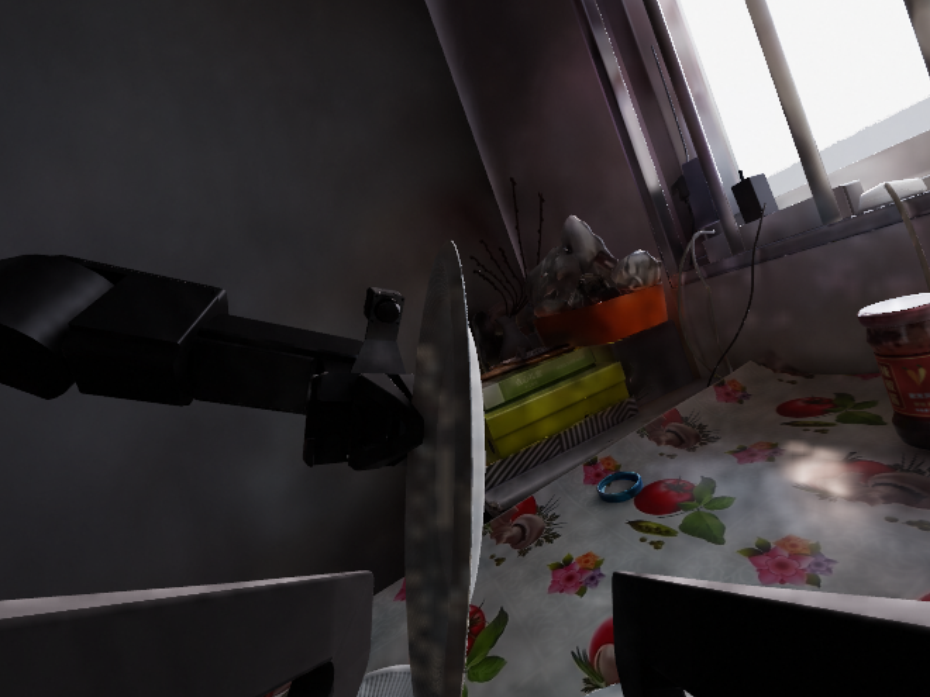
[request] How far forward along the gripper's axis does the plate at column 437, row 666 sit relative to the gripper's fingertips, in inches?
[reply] 2.6 inches
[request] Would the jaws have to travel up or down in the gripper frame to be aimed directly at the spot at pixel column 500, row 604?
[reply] down
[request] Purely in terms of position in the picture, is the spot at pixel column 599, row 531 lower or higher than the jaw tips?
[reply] higher
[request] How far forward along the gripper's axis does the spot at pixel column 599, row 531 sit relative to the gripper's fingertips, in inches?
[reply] 14.5 inches
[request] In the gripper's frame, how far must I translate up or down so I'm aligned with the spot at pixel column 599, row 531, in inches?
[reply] 4.5 inches down
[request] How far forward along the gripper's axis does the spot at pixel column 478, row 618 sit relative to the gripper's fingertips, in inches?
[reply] 12.3 inches
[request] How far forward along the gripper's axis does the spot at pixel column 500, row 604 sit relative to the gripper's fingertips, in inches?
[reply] 12.5 inches
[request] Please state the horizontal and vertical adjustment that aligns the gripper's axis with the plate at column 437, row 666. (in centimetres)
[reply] 2.1 centimetres left, 5.1 centimetres down
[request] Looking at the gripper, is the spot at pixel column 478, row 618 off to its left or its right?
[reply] left
